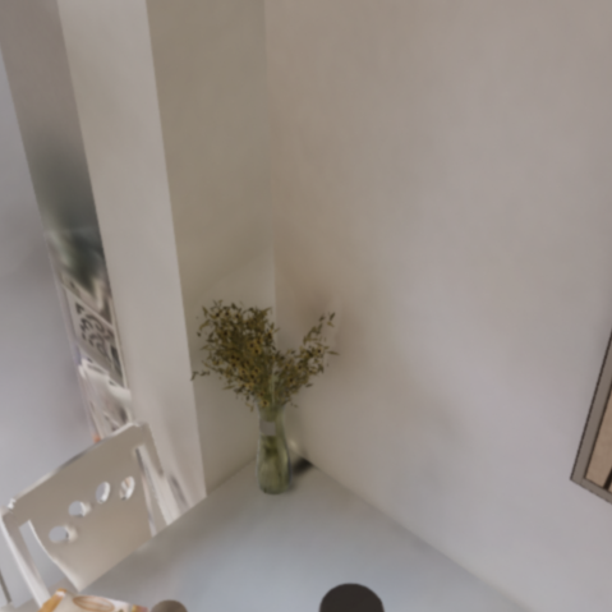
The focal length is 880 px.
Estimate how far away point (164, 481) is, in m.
2.02
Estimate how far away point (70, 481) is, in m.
1.84
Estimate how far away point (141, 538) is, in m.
2.02
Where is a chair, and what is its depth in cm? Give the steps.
Position in the image: (104, 537)
Opposite edges: (16, 563), (162, 469)
Size in the image = sqrt((162 - 16)**2 + (563 - 469)**2) = 174 px
Real size ~ 37.3 cm
Distance = focal length * real size / size in the image = 880 * 37.3 / 174 = 188.6 cm
